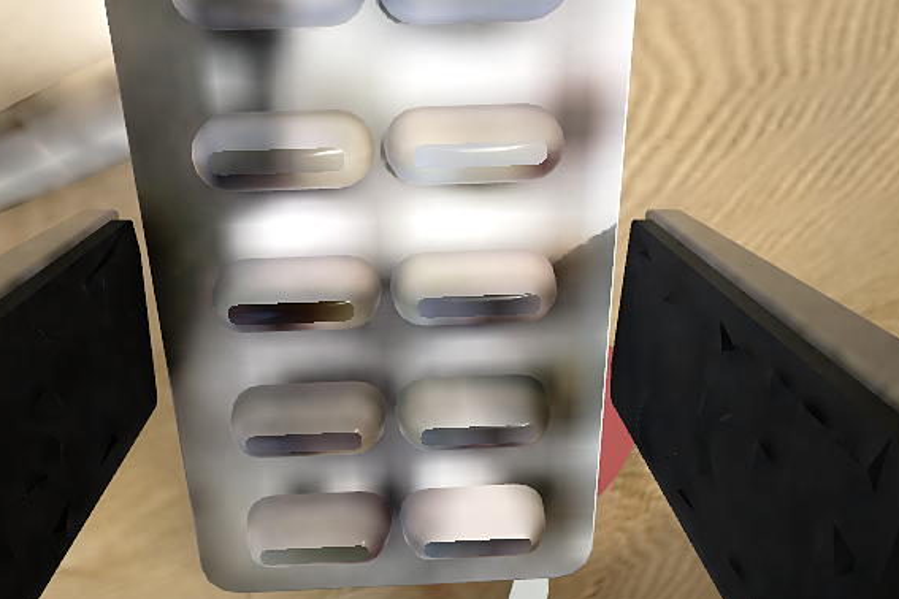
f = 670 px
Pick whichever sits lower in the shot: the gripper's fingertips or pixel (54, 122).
the gripper's fingertips

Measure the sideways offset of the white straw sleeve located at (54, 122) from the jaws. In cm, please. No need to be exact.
9cm to the left

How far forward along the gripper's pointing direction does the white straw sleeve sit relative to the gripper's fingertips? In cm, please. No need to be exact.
11cm

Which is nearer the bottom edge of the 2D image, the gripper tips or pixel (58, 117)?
the gripper tips

